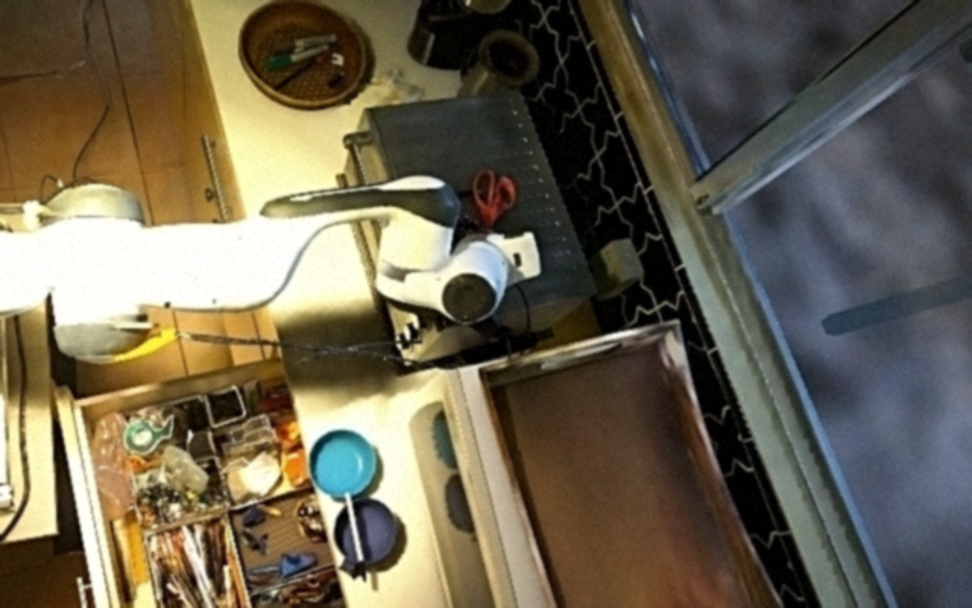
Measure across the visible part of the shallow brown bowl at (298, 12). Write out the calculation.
Actual span: about 25.0 cm
Edges: (257, 9), (345, 97)
Apparent span = sqrt((345 - 257)^2 + (97 - 9)^2) = 124 px
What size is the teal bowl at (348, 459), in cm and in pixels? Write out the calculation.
Actual span: about 11.7 cm
Edges: (340, 428), (340, 497)
Apparent span = 497 - 428 = 69 px
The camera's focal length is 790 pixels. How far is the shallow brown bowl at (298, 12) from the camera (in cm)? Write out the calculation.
Depth = focal length * actual span / apparent span = 790 * 25.0 / 124 = 159.3 cm
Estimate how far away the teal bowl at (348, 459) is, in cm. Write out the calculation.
Depth = focal length * actual span / apparent span = 790 * 11.7 / 69 = 134.0 cm
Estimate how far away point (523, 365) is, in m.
1.180
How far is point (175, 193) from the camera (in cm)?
242.3
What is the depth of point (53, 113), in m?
2.381
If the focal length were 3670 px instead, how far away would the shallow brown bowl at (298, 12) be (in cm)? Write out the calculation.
Depth = focal length * actual span / apparent span = 3670 * 25.0 / 124 = 739.9 cm
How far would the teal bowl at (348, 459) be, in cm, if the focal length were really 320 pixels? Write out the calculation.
Depth = focal length * actual span / apparent span = 320 * 11.7 / 69 = 54.3 cm
